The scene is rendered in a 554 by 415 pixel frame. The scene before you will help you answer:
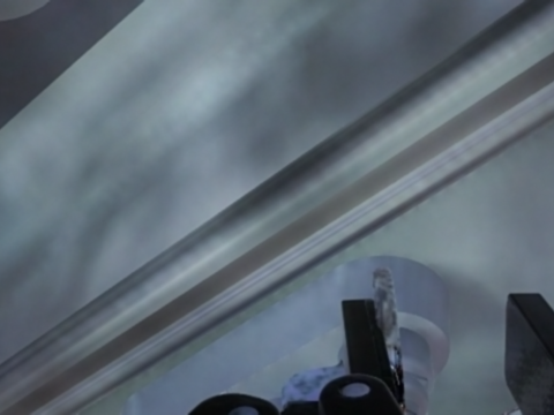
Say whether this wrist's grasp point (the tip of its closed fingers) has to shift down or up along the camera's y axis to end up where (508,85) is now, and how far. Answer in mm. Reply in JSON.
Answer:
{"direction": "up", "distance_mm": 63}

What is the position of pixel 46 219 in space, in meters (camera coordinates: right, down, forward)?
(-0.107, 0.006, 0.367)

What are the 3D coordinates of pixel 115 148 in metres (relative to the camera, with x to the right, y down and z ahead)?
(-0.072, -0.027, 0.350)

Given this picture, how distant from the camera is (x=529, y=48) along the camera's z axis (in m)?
0.215

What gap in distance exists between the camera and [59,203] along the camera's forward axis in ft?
1.196

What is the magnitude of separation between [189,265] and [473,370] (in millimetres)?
126

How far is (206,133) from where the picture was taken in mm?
309

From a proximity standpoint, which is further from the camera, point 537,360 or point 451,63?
point 451,63

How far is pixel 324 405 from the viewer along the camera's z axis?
0.119 meters

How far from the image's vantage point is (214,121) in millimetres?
310

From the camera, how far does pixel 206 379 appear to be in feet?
0.956

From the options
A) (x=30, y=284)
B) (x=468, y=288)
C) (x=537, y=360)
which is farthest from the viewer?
(x=30, y=284)

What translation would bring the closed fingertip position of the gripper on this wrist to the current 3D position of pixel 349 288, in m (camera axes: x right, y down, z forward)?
(-0.011, 0.000, 0.096)

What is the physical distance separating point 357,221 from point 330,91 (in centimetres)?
4.5

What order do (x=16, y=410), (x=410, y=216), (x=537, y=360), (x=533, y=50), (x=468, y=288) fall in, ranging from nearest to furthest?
(x=537, y=360) → (x=533, y=50) → (x=410, y=216) → (x=468, y=288) → (x=16, y=410)

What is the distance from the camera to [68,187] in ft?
1.191

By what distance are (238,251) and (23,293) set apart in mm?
127

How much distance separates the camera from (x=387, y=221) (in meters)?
0.258

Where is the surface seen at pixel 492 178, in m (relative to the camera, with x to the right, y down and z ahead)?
(0.069, -0.009, 0.248)

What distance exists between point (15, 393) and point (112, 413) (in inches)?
1.57

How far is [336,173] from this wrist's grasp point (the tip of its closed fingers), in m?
0.085

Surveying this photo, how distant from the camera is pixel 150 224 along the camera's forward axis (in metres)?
0.297

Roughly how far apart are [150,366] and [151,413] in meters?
0.018

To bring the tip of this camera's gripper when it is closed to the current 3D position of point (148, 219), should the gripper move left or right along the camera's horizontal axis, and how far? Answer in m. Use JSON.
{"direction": "left", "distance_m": 0.084}

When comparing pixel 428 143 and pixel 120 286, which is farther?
pixel 120 286

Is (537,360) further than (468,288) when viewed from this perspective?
No
